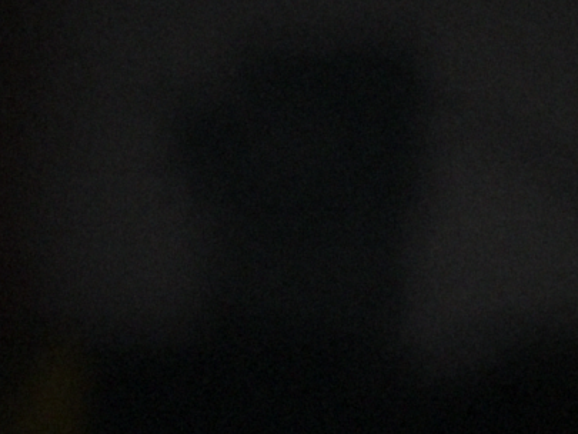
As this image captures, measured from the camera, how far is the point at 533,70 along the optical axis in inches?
3.44

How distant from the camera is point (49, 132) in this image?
0.288 ft

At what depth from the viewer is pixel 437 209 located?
8.9 centimetres

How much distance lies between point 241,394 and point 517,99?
43 millimetres

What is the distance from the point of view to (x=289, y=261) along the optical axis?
0.089 meters

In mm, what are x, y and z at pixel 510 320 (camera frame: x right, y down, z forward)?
(24, 11, 90)

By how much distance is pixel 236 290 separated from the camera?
0.089m

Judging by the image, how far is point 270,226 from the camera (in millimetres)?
89

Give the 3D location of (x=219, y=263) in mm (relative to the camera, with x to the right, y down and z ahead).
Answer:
(-7, 5, 89)

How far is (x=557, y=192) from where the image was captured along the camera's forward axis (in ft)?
0.290

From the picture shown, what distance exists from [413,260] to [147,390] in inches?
1.26

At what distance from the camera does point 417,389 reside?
9.0 centimetres

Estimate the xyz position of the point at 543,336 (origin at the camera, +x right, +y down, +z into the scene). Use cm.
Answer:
(2.7, 1.3, 9.0)

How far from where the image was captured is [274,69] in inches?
3.44

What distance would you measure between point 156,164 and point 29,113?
1.4 cm

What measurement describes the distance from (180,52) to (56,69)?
0.013 metres

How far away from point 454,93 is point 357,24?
1.2 cm
